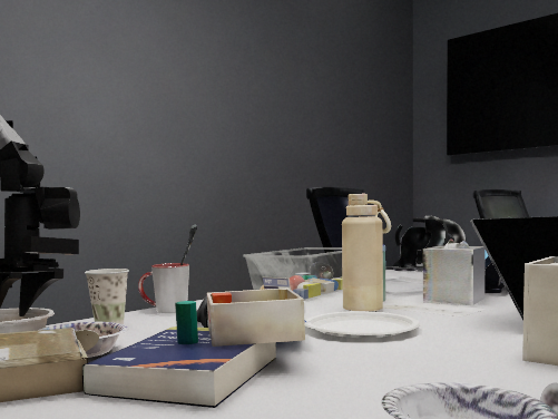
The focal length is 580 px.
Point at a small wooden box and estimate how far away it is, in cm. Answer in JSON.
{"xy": [284, 324], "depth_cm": 81.1}
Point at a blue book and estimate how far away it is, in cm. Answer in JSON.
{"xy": [111, 374], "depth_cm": 72.7}
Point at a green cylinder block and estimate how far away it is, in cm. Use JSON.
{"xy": [183, 310], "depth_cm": 81.9}
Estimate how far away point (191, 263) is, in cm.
282.6
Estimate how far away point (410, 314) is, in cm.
124.1
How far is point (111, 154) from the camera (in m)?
2.50
